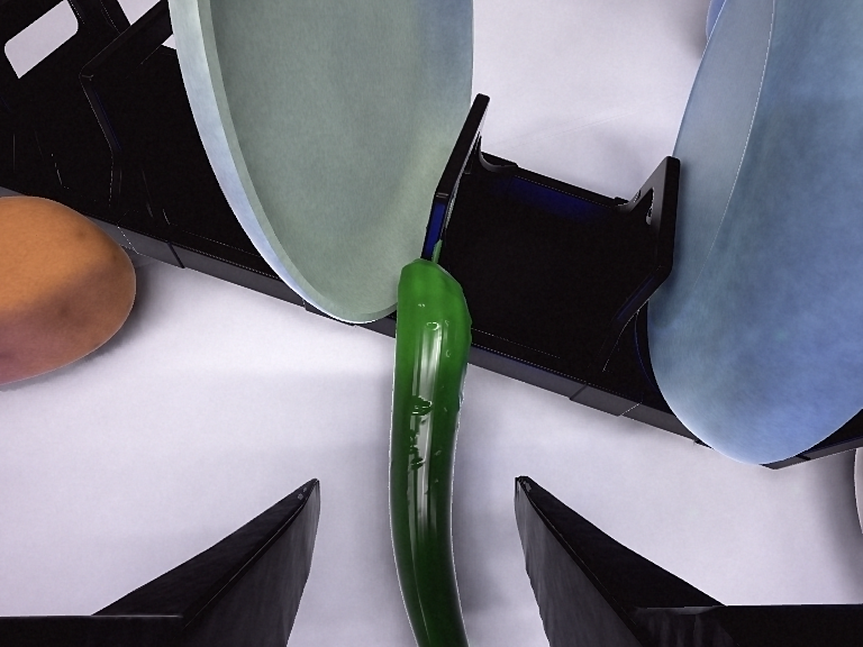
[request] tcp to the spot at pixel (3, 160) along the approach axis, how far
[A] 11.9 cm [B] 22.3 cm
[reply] [A] 11.9 cm
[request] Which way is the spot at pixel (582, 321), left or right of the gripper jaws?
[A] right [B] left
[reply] [A] right
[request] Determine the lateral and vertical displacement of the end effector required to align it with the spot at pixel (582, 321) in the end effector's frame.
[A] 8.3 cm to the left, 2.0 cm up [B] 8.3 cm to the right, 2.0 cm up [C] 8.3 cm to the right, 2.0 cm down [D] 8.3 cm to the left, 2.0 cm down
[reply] [B] 8.3 cm to the right, 2.0 cm up
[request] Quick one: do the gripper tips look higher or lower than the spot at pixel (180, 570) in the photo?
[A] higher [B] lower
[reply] [A] higher
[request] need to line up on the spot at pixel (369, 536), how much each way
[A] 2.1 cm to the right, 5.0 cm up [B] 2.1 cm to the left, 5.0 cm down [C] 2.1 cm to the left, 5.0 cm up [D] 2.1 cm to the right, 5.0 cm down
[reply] [B] 2.1 cm to the left, 5.0 cm down
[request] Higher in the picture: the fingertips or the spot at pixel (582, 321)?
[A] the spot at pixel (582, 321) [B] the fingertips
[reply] [A] the spot at pixel (582, 321)
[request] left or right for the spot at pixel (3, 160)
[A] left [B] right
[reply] [A] left
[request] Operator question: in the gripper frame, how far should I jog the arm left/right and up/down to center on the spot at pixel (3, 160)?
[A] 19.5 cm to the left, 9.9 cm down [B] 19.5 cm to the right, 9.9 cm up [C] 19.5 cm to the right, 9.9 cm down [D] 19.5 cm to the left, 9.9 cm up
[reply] [D] 19.5 cm to the left, 9.9 cm up
